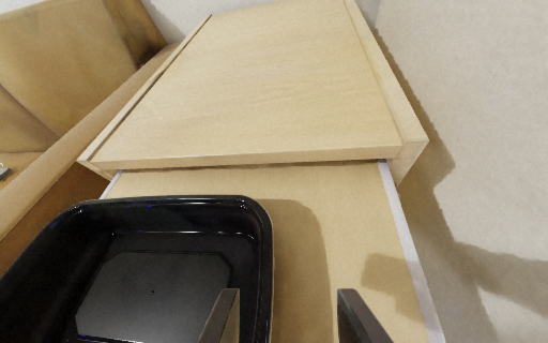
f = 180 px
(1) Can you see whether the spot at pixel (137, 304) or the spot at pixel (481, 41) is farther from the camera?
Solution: the spot at pixel (481, 41)
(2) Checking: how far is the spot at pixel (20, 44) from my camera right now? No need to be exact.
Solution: ~54 centimetres
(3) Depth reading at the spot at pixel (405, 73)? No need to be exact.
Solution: ~36 centimetres
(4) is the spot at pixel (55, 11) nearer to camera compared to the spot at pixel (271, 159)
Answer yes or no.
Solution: no
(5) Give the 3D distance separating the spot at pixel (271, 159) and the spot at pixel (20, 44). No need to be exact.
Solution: ~89 centimetres
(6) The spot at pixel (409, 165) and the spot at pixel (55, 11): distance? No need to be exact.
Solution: ~87 centimetres
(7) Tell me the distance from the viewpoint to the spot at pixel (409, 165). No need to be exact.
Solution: ~18 centimetres
